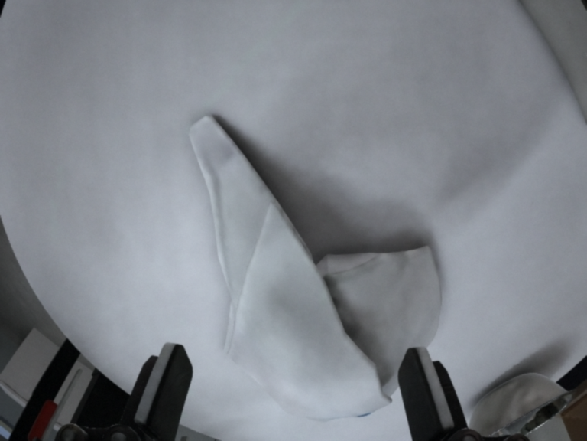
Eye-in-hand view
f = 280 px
closer one (the bowl at [512, 398], the white towel at [279, 310]) ... The white towel.
farther from camera (pixel [67, 209] vs pixel [184, 42]) ... Pixel [67, 209].
pixel [423, 328] camera depth ... 159 mm.
closer one (pixel [274, 25], pixel [37, 200]) ... Pixel [274, 25].
Euclidean distance the bowl at [512, 398] to the white towel at [279, 310] ... 347 mm.
range to pixel [424, 226] ... 160 mm.
